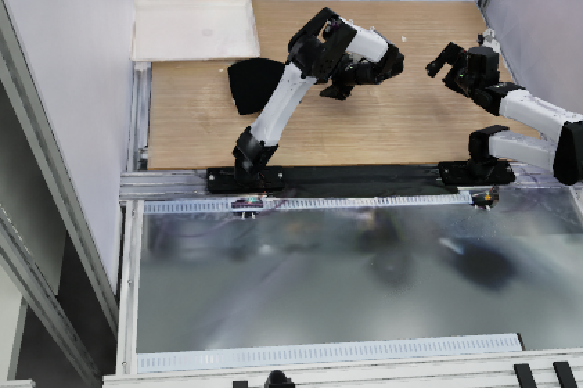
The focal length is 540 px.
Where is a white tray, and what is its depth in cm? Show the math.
Pixel: (161, 38)
Edges: (131, 30), (255, 26)
Span in the image = √((255 − 131)² + (30 − 26)²) = 124 px
Real span ≈ 39.1 cm
Depth = focal length × real span / span in the image = 540 × 39.1 / 124 = 170.3 cm
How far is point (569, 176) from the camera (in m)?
1.097
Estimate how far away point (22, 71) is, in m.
0.691
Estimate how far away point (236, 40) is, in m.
1.690
